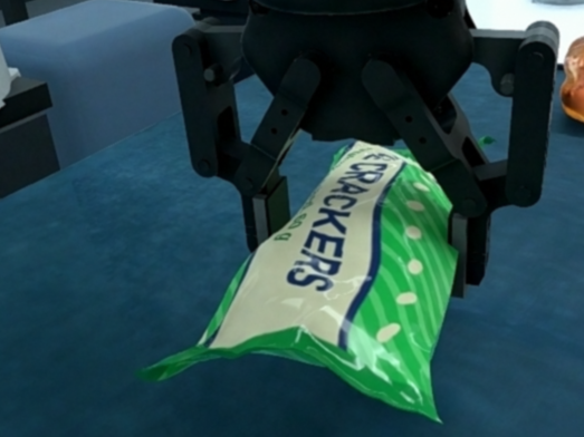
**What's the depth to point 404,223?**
Estimated at 28 cm.

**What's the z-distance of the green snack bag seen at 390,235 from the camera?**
28 cm from the camera.

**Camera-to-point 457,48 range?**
25 cm from the camera.

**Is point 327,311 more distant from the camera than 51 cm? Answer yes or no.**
No

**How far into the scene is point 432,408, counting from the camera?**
Somewhere near 22 cm.

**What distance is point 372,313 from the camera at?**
About 24 cm.

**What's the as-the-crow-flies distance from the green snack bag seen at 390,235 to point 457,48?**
7 cm

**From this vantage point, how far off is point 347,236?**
It's about 28 cm away.

